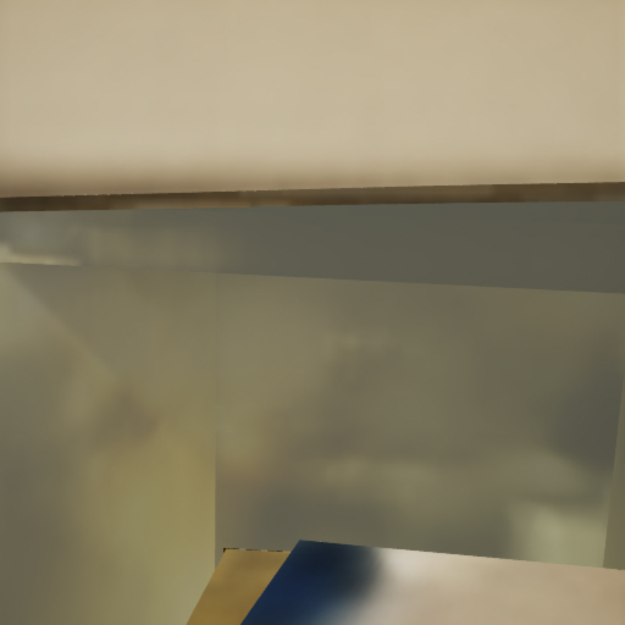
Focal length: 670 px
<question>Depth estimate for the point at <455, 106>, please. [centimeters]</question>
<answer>I'd estimate 6.6 cm.</answer>
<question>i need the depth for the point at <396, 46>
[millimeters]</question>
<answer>The camera is 65 mm from the point at <396, 46>.</answer>
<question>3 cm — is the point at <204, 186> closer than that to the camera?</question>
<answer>nope</answer>
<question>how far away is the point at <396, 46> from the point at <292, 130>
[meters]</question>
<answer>The distance is about 0.013 m.</answer>
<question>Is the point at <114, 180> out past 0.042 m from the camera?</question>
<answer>yep</answer>
